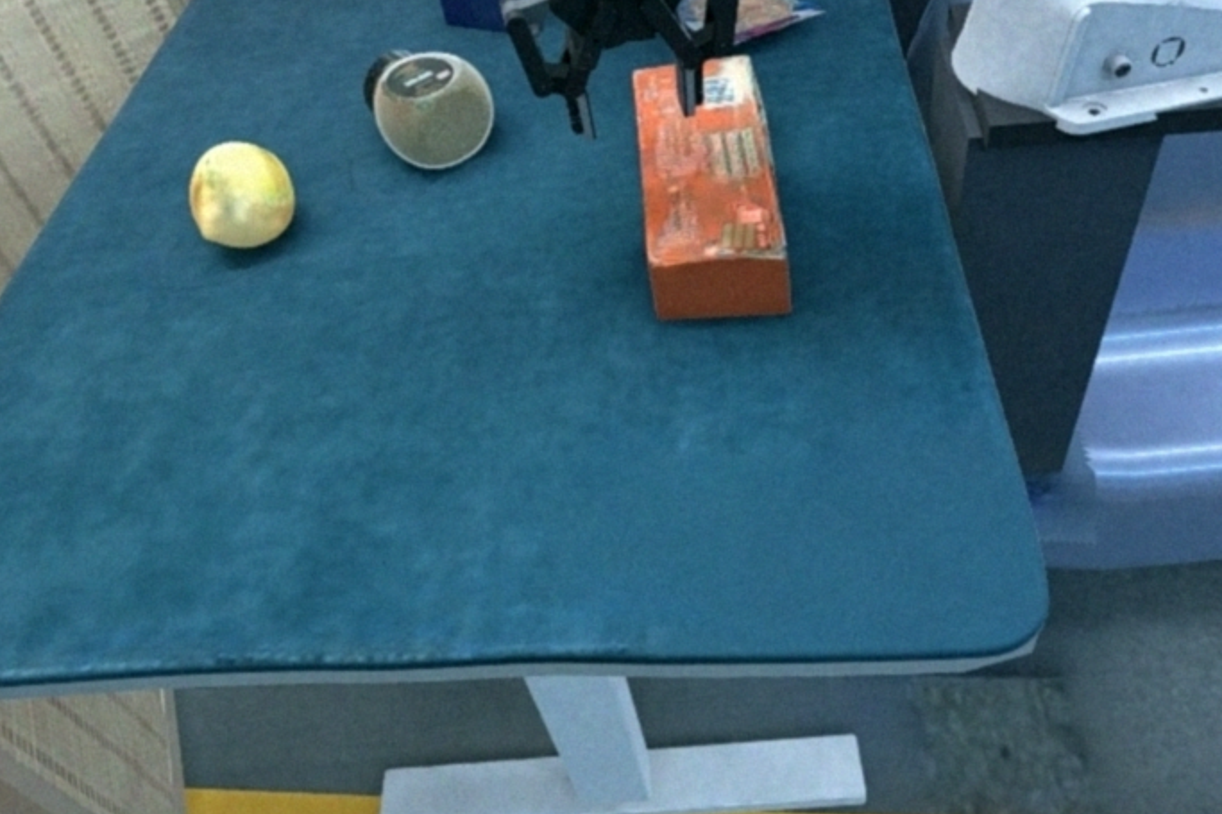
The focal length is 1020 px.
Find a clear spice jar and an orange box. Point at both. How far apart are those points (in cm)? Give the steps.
Clear spice jar: pixel (415, 117), depth ≈ 77.3 cm
Orange box: pixel (732, 247), depth ≈ 63.5 cm
Offset in the image plane ≈ 25.0 cm
Depth offset = 77.3 - 63.5 = 13.8 cm
Total distance = sqrt(offset in the image plane^2 + depth offset^2) = sqrt(25.0^2 + 13.8^2) = 28.6 cm
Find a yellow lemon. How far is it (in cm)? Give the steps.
Position in the image: (229, 185)
Opposite edges: (189, 195), (292, 195)
Apparent span = 292 - 189 = 103 px
Actual span ≈ 7.1 cm
Distance = focal length * actual span / apparent span = 1020 * 7.1 / 103 = 70.3 cm
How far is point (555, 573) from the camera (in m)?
0.552
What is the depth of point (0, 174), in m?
1.084
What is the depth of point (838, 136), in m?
0.778
